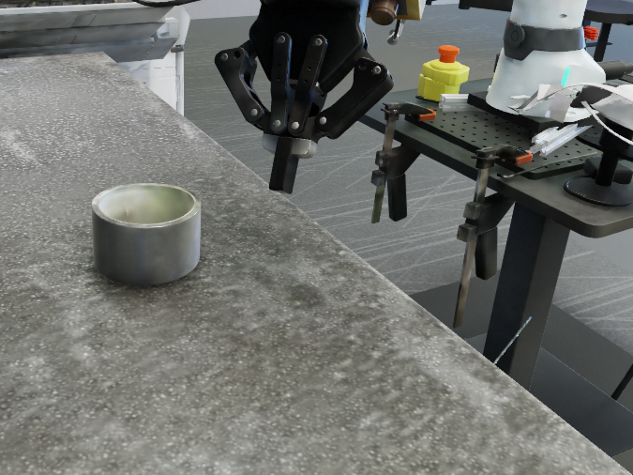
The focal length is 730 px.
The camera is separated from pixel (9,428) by 39 cm.
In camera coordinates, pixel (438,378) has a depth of 47 cm.
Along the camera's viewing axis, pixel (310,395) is 44 cm out.
